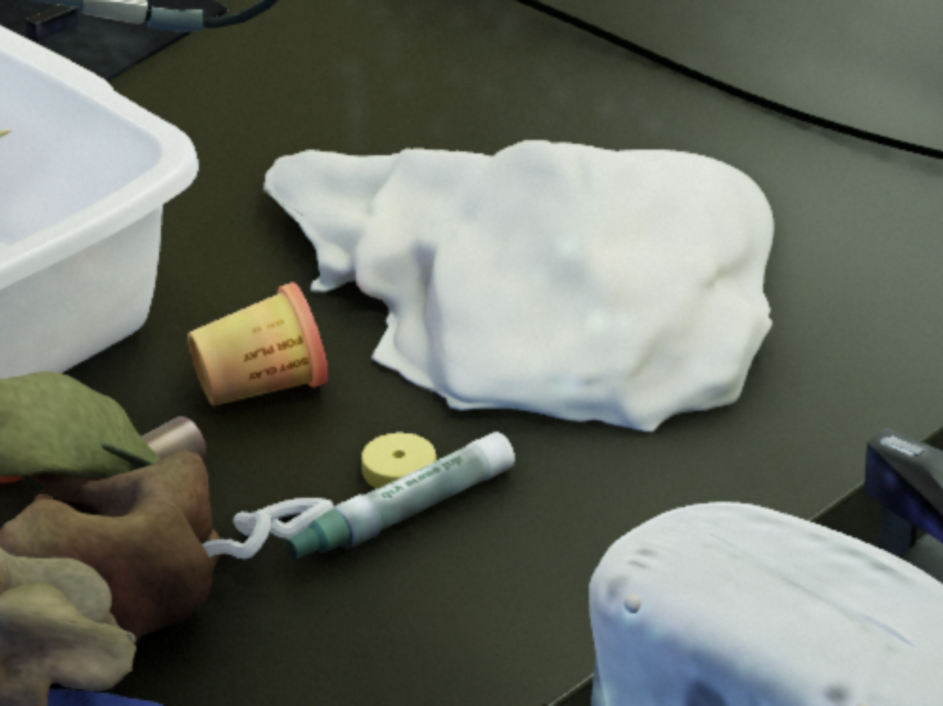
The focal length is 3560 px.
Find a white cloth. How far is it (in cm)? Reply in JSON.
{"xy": [574, 271], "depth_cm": 176.2}
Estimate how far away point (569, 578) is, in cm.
164.0
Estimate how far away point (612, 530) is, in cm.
167.1
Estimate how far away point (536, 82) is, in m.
2.020
